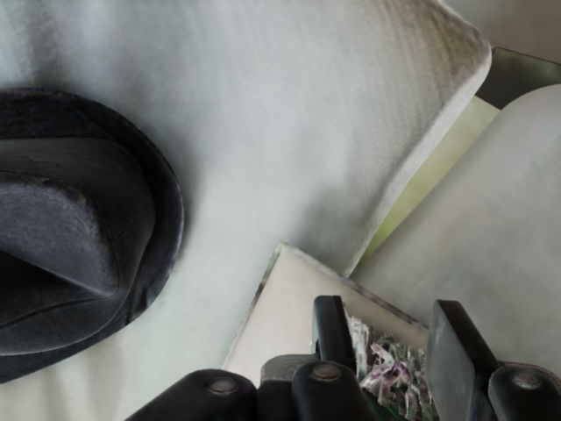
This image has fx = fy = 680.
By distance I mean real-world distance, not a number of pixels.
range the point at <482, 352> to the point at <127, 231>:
31 centimetres
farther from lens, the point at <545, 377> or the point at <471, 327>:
the point at <471, 327>
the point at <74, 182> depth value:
38 centimetres
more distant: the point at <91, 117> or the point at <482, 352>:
the point at <91, 117>
